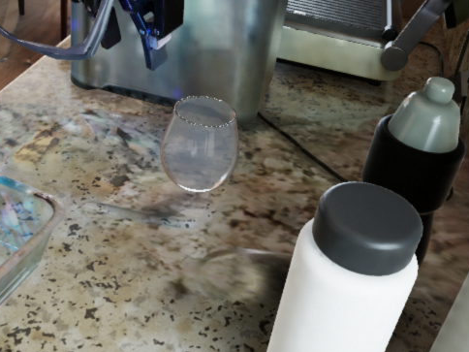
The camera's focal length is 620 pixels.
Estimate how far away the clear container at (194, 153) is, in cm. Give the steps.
Physical size ≈ 10.7 cm
Edge pixels: (199, 96), (199, 192)
Apparent size = 192 - 96 = 96 px
Distance from the camera = focal length * physical size / apparent size = 620 * 10.7 / 96 = 69.1 cm
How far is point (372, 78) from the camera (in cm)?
95.5
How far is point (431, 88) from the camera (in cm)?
43.1
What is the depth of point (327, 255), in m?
0.333
